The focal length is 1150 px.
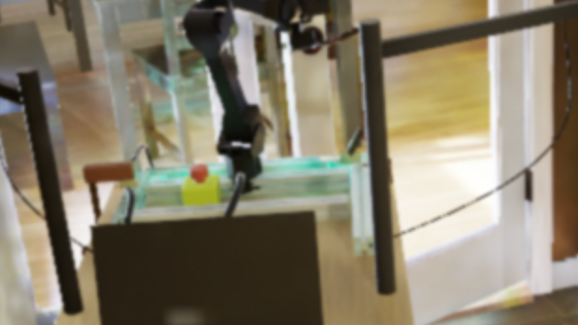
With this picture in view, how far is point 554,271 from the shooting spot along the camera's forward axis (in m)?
3.36

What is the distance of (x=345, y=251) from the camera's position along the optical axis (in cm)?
210.0

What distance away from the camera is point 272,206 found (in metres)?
2.23

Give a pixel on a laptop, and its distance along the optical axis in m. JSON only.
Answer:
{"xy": [214, 286], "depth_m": 1.731}

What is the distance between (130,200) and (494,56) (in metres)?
1.23

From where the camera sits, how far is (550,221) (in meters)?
3.30

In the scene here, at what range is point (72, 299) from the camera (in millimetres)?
1956

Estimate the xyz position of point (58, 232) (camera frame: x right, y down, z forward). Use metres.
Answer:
(-0.380, 0.117, 1.910)

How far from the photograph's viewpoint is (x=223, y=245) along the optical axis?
1.72 m

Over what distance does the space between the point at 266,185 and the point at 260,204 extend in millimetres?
139

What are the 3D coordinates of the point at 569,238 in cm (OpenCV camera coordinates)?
(82.7, 22.3, 335.3)

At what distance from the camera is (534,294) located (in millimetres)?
3380

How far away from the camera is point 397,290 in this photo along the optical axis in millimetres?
1939
